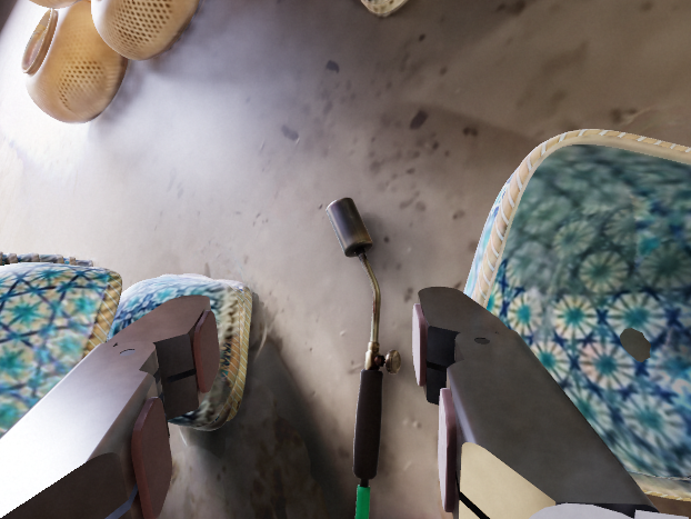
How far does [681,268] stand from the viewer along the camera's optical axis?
13.33 inches

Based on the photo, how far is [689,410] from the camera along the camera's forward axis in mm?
322

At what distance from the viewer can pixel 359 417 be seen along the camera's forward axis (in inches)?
18.47

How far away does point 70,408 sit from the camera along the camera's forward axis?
4.34 inches

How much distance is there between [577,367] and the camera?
1.207ft

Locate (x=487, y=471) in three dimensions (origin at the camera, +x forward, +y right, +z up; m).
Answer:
(0.092, 0.031, -0.047)

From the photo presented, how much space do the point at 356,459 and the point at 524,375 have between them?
39.2cm

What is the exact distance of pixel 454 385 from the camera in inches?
4.58

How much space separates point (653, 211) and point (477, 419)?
0.32 metres

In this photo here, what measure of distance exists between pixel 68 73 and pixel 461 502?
1362 mm

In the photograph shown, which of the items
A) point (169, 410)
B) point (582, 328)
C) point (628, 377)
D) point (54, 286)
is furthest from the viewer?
point (54, 286)

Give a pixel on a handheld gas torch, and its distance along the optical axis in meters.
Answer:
(367,469), 0.453 meters

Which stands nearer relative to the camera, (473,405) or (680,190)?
(473,405)

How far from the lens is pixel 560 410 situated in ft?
0.34

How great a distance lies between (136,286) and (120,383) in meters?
0.54

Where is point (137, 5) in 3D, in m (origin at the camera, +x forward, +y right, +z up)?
(0.909, -0.459, 0.560)

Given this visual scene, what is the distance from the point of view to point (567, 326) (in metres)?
0.38

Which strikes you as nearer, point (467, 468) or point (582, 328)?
point (467, 468)
